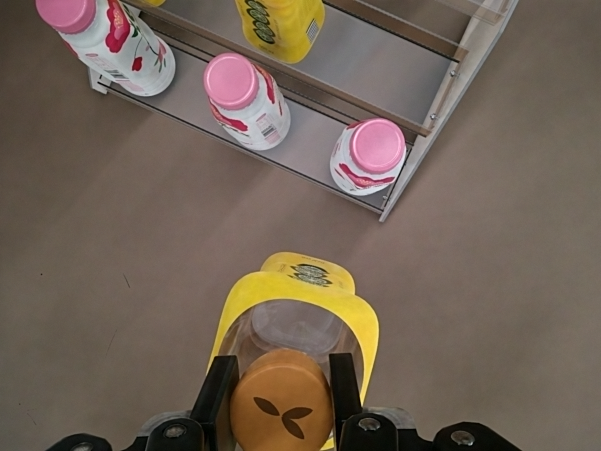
- the point at (211, 233) depth estimate: 60 cm
- more distant of the point at (250, 206) / the point at (256, 20): The point at (250, 206)
- nearest to cam (the point at (416, 213)|the white bottle seen at (108, 33)): The white bottle seen at (108, 33)
- depth of the point at (30, 72): 60 cm
